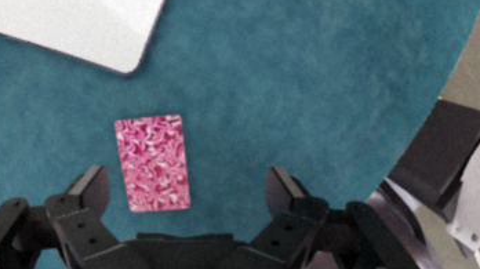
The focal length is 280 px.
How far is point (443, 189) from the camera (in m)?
0.274
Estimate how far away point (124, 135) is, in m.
0.233
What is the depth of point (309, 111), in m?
0.236
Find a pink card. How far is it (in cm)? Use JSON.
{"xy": [155, 152], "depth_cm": 23.8}
